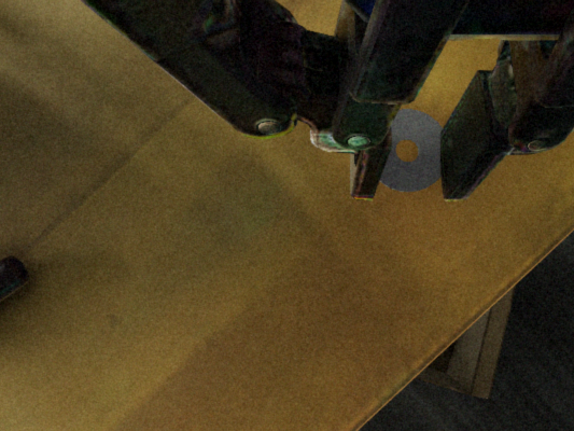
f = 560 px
[request] In terms of depth, which comes first from the camera: point 344,127 or point 343,167?
[reply] Point 344,127.
[request] Compute the depth of point 472,273 in camera coordinates. In cm, please. No need to be exact.
[reply] 22 centimeters.
[request] Do you think point 549,129 or point 340,325 is closer to the camera?
[reply] Point 549,129.
[request] What's the distance from my viewpoint to point 485,80 in cm? No need to be exact.
[reply] 14 centimeters.
